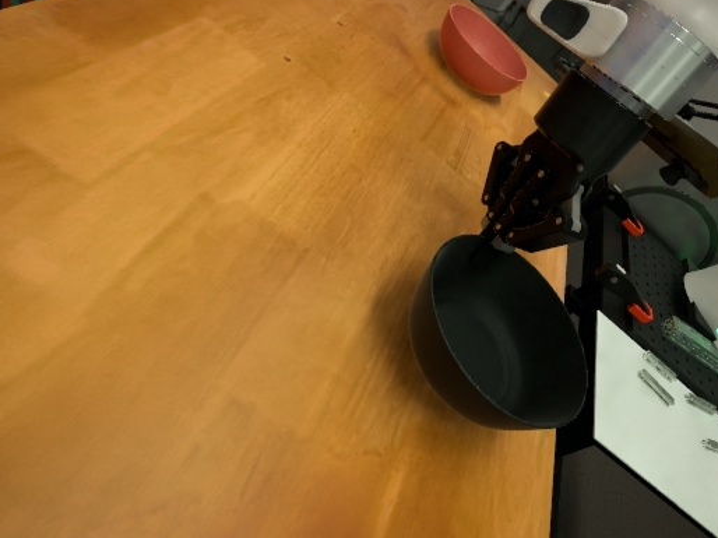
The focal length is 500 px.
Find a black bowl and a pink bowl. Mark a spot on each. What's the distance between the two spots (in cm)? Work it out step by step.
Black bowl: pixel (478, 358), depth: about 44.7 cm
Pink bowl: pixel (472, 56), depth: about 76.7 cm
Gap in the image plane: about 40.5 cm
Depth gap = 76.7 - 44.7 = 32.0 cm
Straight-line distance = sqrt(gap in the image plane^2 + depth gap^2) = sqrt(40.5^2 + 32.0^2) = 51.6 cm
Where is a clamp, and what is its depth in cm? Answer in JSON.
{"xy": [609, 197], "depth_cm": 84.1}
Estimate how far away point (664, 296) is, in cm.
79.4
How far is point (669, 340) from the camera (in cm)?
71.9
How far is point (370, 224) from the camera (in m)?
0.500
